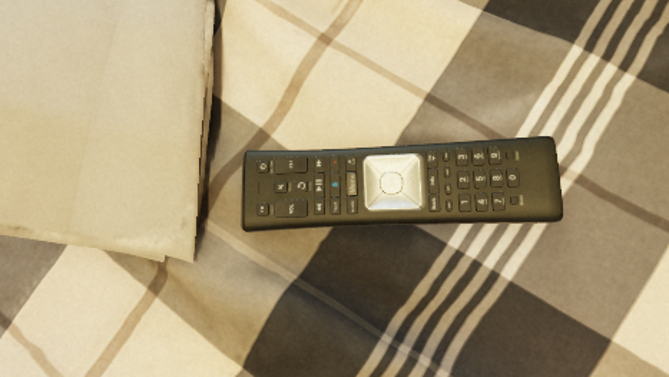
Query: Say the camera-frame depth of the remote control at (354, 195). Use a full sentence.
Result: The estimated depth of the remote control at (354, 195) from the camera is 25.7 centimetres.
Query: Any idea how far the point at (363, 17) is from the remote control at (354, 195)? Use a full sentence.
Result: The actual distance between the point at (363, 17) and the remote control at (354, 195) is close to 13.1 centimetres.
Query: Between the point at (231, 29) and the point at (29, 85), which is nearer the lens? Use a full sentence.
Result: From the camera's viewpoint, the closer of the point at (29, 85) and the point at (231, 29) is the point at (29, 85).
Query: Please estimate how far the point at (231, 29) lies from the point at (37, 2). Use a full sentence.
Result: The straight-line distance between the point at (231, 29) and the point at (37, 2) is 11.9 centimetres.
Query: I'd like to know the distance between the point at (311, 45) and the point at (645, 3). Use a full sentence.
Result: The point at (311, 45) and the point at (645, 3) are 21.1 centimetres apart.
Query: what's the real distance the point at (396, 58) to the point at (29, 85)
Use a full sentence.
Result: Between the point at (396, 58) and the point at (29, 85), the distance is 22.5 centimetres.
